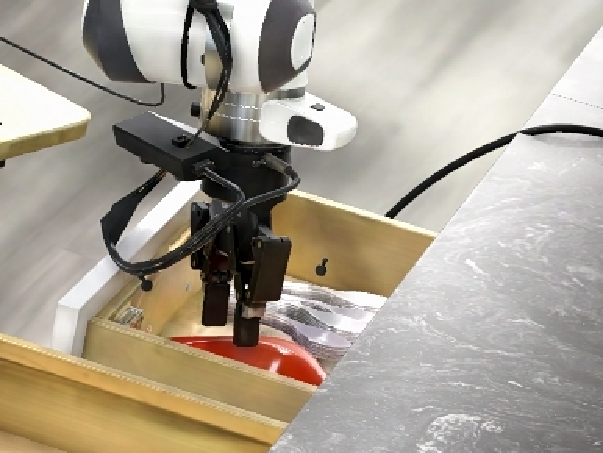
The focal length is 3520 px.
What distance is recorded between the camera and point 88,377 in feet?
9.141

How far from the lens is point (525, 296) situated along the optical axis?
9.465 ft

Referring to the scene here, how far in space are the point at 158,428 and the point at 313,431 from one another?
0.228 meters

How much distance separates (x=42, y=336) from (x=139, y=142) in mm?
1704

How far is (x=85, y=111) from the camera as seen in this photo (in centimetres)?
302.1

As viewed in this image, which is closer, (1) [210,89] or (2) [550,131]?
(1) [210,89]

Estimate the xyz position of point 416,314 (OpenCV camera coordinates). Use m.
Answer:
(0.092, 0.070, 2.811)

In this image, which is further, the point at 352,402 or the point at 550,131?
the point at 550,131

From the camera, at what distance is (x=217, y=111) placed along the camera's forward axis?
115.49 inches

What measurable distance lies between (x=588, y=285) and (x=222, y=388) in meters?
0.325

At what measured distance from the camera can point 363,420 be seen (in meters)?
2.622

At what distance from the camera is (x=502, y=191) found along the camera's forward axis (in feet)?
10.102

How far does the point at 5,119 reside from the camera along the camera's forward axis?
2.970 meters

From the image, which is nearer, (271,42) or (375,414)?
(375,414)

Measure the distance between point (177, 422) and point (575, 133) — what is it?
0.629m

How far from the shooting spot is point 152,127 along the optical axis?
294.8 centimetres

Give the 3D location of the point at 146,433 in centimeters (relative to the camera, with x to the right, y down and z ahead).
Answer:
(-12.3, 16.4, 278.8)
